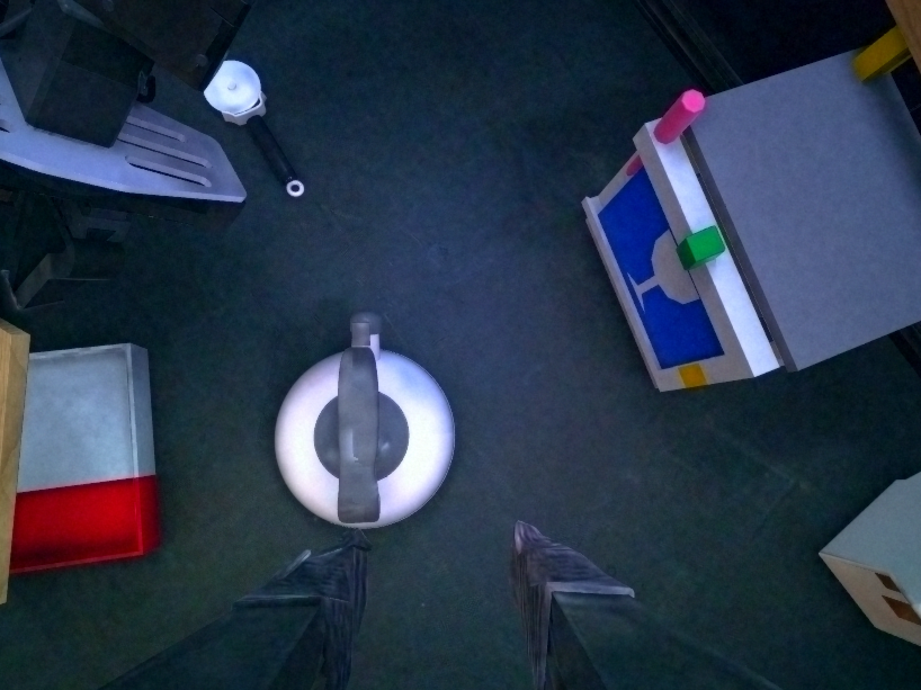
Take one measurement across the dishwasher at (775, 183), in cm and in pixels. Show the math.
Real span ≈ 15.2 cm
Edges: (736, 87), (844, 352)
Span in the image = √((844 - 736)² + (352 - 87)²) = 286 px
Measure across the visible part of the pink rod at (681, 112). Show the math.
Real span ≈ 3.2 cm
Edges: (657, 140), (701, 92)
Span in the image = √((701 - 657)² + (140 - 92)²) = 65 px
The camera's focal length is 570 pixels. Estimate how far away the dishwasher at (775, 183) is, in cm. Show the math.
Distance = focal length · real span / span in the image = 570 · 15.2 / 286 = 30.3 cm
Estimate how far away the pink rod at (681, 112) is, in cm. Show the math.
Distance = focal length · real span / span in the image = 570 · 3.2 / 65 = 28.1 cm
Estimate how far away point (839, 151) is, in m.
0.310
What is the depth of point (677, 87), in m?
0.480
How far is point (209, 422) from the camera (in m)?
0.407
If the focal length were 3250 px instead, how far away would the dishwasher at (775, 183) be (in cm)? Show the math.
Distance = focal length · real span / span in the image = 3250 · 15.2 / 286 = 172.7 cm
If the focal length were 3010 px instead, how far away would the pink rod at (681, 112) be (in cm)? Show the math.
Distance = focal length · real span / span in the image = 3010 · 3.2 / 65 = 148.2 cm
